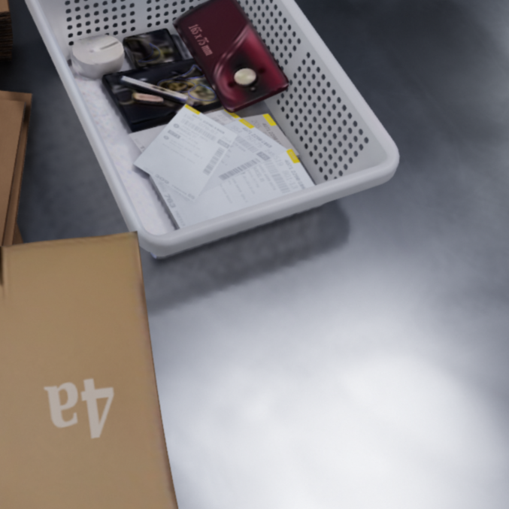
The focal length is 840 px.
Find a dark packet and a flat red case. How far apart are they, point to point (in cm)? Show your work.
Dark packet: pixel (146, 49), depth ≈ 107.8 cm
Flat red case: pixel (228, 44), depth ≈ 106.6 cm
Offset in the image plane ≈ 10.4 cm
Depth offset = 107.8 − 106.6 = 1.2 cm
Distance = √(offset in the image plane² + depth offset²) = √(10.4² + 1.2²) = 10.5 cm
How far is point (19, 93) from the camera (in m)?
1.011
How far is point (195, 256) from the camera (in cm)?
92.2
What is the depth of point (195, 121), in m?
1.015
